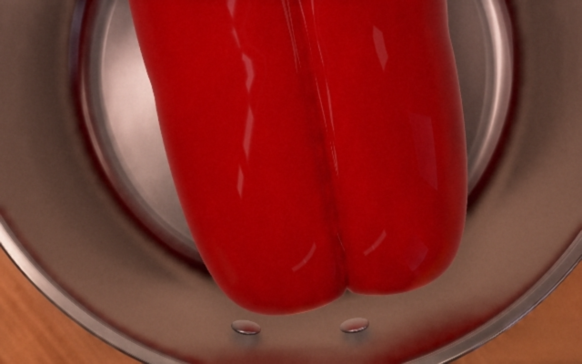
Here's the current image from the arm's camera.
[request] Quick one: depth of the spot at (325, 273)?
[reply] 0.062 m
[request] distance camera the spot at (269, 328)
[reply] 0.086 m
[request] How far away does the spot at (408, 156) sit from the point where this was shot?
[reply] 0.059 m
